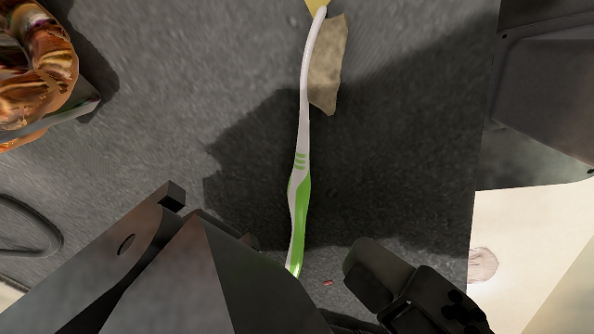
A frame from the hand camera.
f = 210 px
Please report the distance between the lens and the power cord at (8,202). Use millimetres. 165
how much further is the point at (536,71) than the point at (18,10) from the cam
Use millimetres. 219
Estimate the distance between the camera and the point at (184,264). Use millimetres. 21
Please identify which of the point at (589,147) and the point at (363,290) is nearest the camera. point at (363,290)
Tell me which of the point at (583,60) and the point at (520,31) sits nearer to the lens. point at (583,60)
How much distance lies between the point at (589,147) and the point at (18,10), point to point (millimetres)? 497
